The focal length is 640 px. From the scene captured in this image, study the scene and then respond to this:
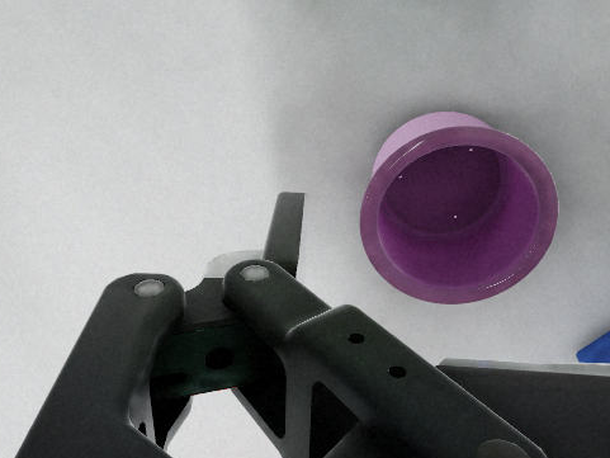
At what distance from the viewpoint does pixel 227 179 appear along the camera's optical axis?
0.759 ft

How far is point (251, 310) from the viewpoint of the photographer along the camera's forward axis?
0.108 m

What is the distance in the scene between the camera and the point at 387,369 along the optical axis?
86mm

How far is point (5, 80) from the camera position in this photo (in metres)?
0.218

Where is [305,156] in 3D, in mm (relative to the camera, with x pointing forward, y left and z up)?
(226, 0, 25)

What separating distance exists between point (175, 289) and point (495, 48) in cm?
14.5

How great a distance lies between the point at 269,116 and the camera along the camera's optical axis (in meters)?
0.220

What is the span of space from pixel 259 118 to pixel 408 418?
6.21 inches

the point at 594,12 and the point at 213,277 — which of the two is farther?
the point at 594,12

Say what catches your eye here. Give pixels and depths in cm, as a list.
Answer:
- small bowl (499,213): 22.4 cm

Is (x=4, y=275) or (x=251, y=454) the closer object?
(x=4, y=275)

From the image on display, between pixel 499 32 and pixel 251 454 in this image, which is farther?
pixel 251 454

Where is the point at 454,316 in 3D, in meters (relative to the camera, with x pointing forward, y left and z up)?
(0.254, -0.059, -0.034)

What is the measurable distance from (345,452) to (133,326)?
0.131ft

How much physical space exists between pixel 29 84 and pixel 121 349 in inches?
6.06

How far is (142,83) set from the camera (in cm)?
21.7

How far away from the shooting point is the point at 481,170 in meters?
0.220

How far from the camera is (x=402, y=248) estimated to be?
8.62 inches
